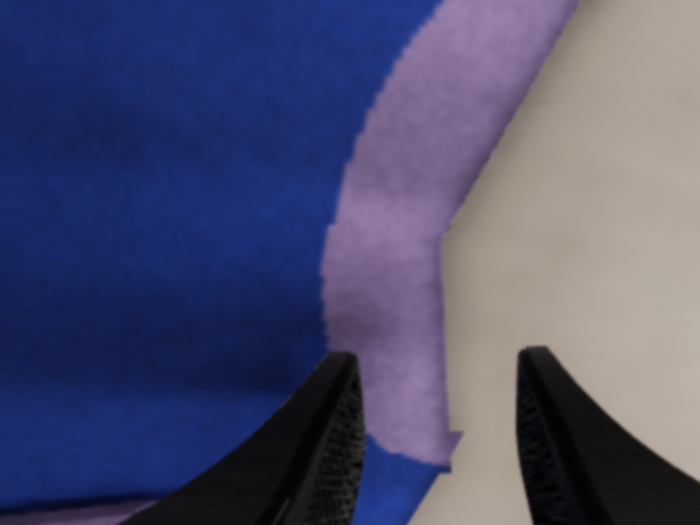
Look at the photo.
depth from camera for point <491, 91>
A rough figure will do. Tell me briefly.
Along the camera's viewing axis, point <491, 91> is 12 cm out.
depth from camera for point <341, 227>
A rough figure will do. Tell me briefly.
Along the camera's viewing axis, point <341, 227> is 13 cm out.
depth from camera for point <576, 288>
A rough figure will do. Tell me briefly.
Along the camera's viewing axis, point <576, 288> is 15 cm out.
